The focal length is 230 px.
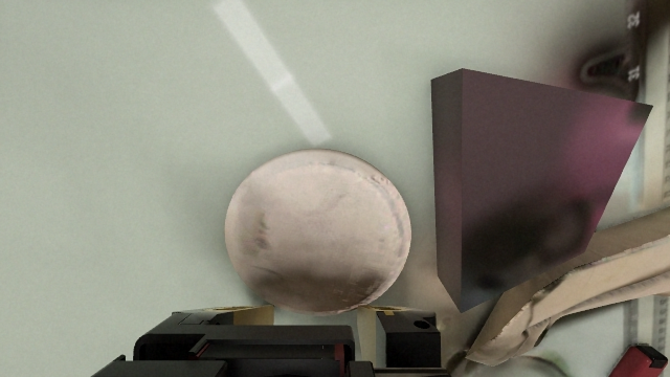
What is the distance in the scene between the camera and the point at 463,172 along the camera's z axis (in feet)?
0.334

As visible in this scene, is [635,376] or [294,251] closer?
[294,251]

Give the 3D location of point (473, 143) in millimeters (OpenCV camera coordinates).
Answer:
(60, -19, 98)

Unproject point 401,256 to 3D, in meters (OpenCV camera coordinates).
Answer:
(0.041, 0.041, 0.139)

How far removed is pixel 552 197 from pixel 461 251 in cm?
4.7

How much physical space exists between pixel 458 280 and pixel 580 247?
61 millimetres

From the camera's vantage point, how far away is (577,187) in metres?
0.104

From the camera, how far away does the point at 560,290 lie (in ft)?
0.423

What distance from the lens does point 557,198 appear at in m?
0.106

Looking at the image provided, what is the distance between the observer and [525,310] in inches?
5.34

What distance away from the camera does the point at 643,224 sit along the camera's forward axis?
0.134 meters

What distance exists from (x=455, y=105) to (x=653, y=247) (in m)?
0.138

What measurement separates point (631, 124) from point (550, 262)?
0.070m

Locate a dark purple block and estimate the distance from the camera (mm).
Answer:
(561, 154), 99 mm

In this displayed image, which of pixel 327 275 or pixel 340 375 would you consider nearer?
pixel 340 375

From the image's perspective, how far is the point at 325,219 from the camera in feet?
0.418

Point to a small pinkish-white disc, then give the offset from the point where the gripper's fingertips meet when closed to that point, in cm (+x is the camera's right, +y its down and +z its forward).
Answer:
[292, 221], offset (-1.1, -6.7, -2.5)

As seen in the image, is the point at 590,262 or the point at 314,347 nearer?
the point at 314,347

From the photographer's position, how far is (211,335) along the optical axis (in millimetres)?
72
